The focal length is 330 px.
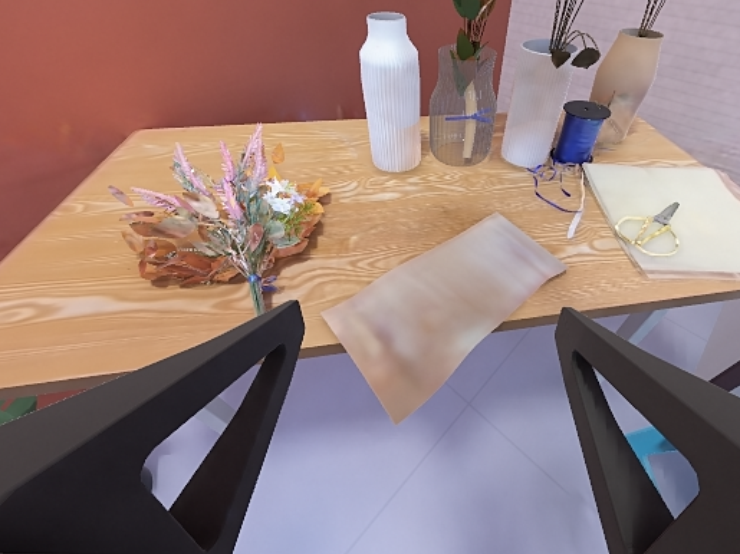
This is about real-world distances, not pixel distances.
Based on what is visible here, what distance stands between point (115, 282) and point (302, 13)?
0.81 metres

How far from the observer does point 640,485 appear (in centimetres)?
7.4

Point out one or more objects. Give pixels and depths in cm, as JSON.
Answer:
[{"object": "wrapping paper", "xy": [427, 323], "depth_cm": 39.0}, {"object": "flower bouquet", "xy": [282, 236], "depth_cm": 44.8}, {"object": "white ribbed vase", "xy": [390, 147], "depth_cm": 57.9}]

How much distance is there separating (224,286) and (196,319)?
53mm

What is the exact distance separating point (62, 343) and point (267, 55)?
79.3 centimetres

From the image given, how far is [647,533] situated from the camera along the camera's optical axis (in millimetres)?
70

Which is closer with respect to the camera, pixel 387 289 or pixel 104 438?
pixel 104 438

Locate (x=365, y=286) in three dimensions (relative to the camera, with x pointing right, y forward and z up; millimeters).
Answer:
(9, 454, -6)

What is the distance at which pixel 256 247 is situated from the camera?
0.45 meters

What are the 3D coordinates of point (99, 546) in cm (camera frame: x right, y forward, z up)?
(-3.7, 6.4, -3.9)

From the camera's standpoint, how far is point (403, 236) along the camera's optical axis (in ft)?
1.66

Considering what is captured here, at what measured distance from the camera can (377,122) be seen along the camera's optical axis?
556mm

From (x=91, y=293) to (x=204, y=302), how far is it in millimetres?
150

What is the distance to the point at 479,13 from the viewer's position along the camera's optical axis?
0.44m

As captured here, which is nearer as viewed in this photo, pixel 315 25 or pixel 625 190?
pixel 625 190

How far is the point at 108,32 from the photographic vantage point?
0.73 metres

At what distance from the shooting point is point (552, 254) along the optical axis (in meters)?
0.42

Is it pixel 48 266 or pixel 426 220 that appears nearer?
pixel 426 220
